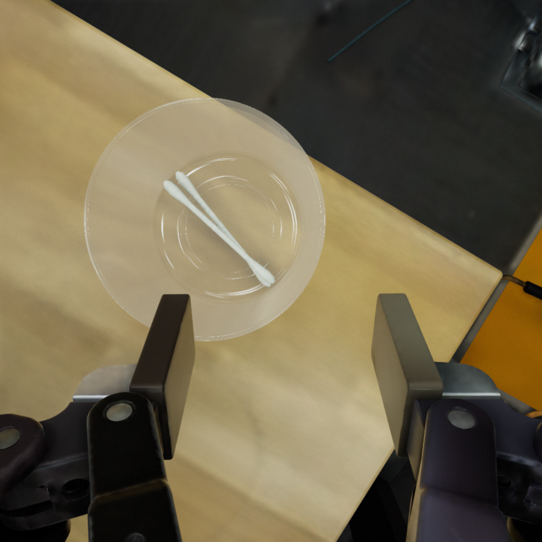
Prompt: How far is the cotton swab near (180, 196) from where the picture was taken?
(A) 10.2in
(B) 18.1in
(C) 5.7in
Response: (A)

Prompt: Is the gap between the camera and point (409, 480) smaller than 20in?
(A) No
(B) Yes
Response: (A)

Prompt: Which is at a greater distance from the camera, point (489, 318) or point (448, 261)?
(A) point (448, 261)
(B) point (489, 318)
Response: (B)

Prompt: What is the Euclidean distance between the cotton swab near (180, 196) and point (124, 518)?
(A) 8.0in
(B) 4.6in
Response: (A)

